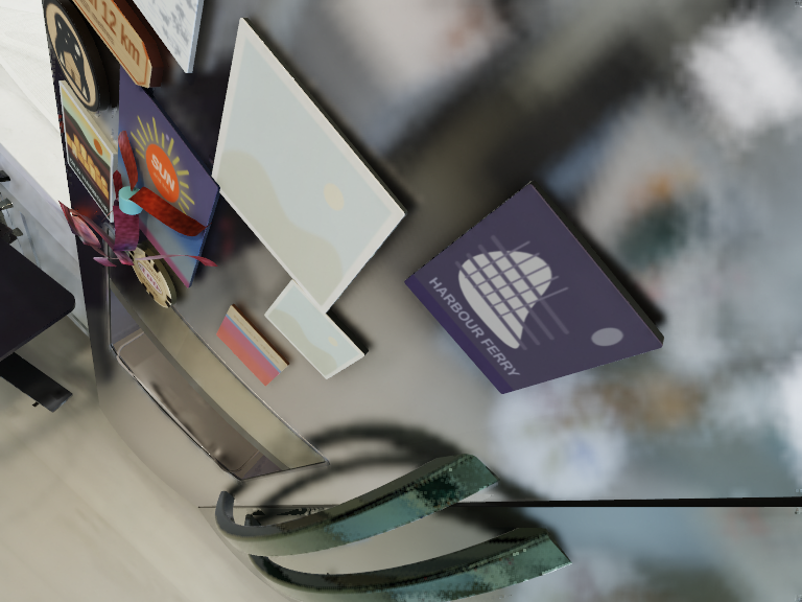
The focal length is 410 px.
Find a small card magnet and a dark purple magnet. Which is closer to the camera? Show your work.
Small card magnet: at (323, 336), depth ~ 24.8 cm
Dark purple magnet: at (514, 267), depth ~ 15.0 cm
Depths: 15.0 < 24.8
Closer to the camera: dark purple magnet
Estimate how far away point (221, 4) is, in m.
0.163
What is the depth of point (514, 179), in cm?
13.6
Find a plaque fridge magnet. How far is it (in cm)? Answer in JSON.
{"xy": [127, 49], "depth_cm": 20.6}
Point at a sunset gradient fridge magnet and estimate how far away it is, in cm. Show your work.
Pixel: (252, 348)
Opposite edges: (224, 318), (277, 375)
Size in pixels = sqrt((277 - 224)**2 + (375 - 318)**2) = 78 px
Physical size ~ 6.0 cm
Depth = focal length * physical size / size in pixels = 410 * 6.0 / 78 = 31.5 cm
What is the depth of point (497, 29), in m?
0.114
